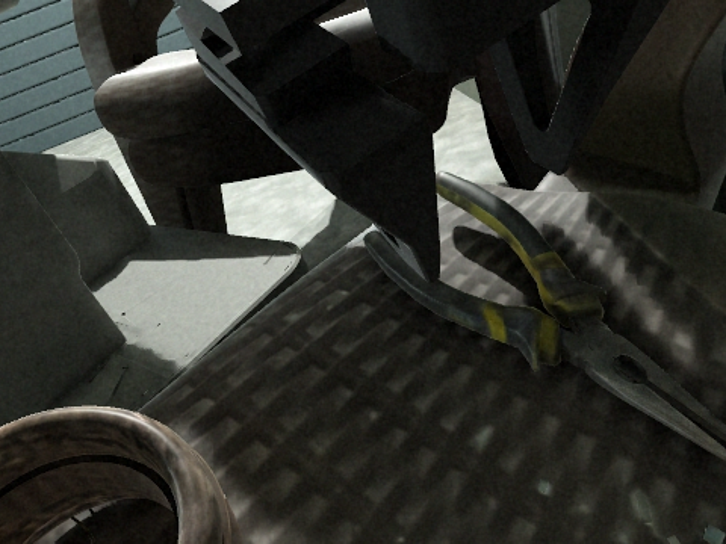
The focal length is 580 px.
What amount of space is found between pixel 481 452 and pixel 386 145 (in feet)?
0.58

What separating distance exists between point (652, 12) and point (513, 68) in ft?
0.15

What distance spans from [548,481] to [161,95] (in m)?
0.59

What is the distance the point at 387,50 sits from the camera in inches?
4.20

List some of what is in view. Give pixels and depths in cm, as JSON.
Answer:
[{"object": "hollow brown ring", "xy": [8, 482], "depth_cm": 19.8}]

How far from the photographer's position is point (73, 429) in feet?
0.64

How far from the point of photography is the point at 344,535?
22.6cm

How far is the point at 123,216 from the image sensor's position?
0.71 meters

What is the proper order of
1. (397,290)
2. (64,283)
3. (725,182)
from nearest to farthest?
1. (397,290)
2. (64,283)
3. (725,182)

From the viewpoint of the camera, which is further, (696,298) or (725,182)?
(725,182)

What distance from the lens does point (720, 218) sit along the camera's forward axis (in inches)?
10.14

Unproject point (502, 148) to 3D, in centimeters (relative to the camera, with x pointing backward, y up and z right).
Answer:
(-64.3, 13.8, 15.7)

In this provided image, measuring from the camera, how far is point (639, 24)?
0.409 feet

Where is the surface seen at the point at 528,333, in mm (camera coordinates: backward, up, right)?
(-241, -26, 70)

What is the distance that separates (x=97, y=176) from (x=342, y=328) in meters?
0.52

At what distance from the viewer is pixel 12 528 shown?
0.21m

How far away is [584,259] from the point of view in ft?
0.91

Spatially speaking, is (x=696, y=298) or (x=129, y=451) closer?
(x=129, y=451)
